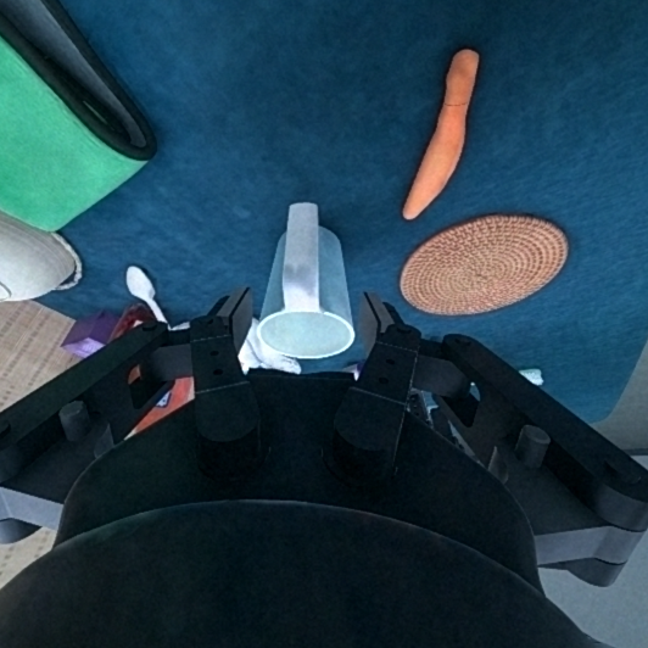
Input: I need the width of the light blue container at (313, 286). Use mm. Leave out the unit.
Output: 66
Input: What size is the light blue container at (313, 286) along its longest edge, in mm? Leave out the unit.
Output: 121
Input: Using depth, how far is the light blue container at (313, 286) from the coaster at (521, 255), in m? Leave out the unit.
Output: 0.233
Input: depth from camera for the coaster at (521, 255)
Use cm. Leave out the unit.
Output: 29.3
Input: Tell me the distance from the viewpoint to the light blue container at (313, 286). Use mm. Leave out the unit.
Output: 195
